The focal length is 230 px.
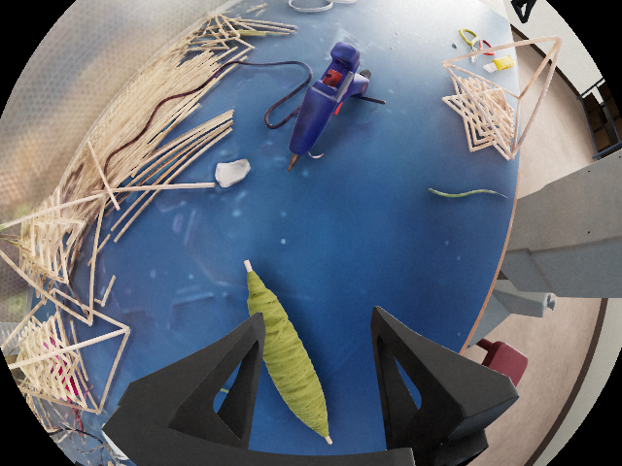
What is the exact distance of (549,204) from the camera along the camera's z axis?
257mm

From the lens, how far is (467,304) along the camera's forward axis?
7.69 inches

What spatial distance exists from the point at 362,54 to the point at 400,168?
0.19 m

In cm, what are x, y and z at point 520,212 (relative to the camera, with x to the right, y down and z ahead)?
(44.9, -4.5, 34.2)

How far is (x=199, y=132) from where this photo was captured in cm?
21.7

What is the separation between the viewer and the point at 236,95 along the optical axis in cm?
23.1

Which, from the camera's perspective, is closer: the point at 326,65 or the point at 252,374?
the point at 252,374

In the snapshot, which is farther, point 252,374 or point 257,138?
point 257,138

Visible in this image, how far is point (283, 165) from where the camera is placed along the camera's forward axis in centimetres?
21.6

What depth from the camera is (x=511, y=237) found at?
0.34 meters

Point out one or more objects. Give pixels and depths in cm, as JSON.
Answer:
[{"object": "stick pyramid", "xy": [518, 146], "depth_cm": 16.7}, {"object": "green twine spool", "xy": [293, 356], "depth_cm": 15.6}, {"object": "hot glue gun", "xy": [344, 79], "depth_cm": 15.4}]

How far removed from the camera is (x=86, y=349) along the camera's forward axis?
175 mm

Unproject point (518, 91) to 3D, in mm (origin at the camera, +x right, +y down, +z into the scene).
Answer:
(416, -284, 257)

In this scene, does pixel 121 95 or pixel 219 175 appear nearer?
pixel 219 175

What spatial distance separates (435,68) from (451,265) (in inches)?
11.55

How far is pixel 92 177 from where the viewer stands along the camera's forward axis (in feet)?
0.66

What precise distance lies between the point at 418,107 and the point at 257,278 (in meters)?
0.27

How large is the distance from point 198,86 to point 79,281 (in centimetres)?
30.9
